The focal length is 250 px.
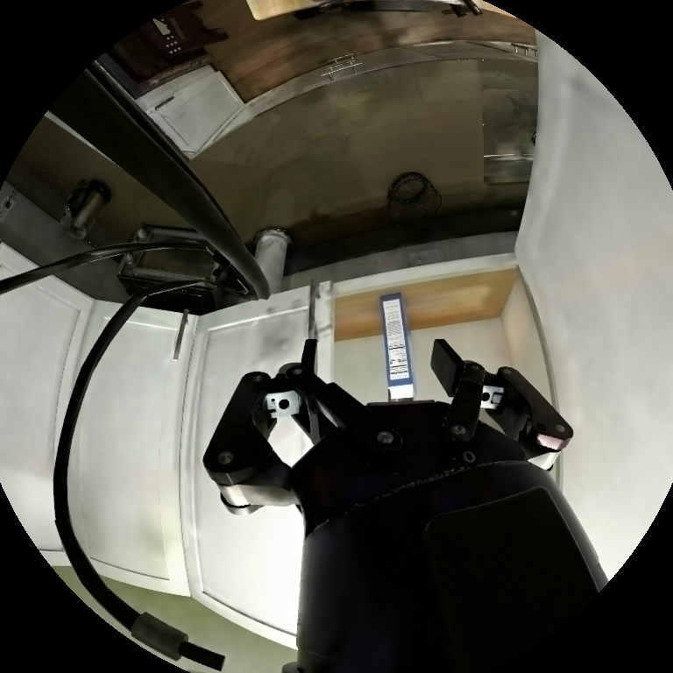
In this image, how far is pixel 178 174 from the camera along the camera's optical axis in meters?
0.02

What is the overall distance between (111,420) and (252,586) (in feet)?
1.95

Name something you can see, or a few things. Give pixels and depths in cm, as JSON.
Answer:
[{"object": "shiny container", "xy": [83, 204], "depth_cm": 49.7}, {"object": "blue box", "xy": [394, 324], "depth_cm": 55.0}]

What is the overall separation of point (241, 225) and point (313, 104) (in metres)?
0.58

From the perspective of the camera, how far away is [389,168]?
2.281 feet

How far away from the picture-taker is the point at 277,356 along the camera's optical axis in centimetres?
56.0

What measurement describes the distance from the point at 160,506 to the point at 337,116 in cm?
120.6

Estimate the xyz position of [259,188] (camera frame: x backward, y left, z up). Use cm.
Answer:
(-76.6, 27.3, 52.5)

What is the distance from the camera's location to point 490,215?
0.79 meters

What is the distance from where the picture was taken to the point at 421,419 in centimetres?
8.9

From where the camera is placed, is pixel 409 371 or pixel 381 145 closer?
pixel 409 371

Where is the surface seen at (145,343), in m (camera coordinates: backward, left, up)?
(-0.626, 0.588, -0.023)

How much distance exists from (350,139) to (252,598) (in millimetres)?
1271

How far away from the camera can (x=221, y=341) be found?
0.65m

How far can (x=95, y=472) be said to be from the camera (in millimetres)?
420

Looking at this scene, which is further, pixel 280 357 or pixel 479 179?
pixel 479 179

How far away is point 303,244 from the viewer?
1.05 metres

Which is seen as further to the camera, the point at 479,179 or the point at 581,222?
the point at 479,179
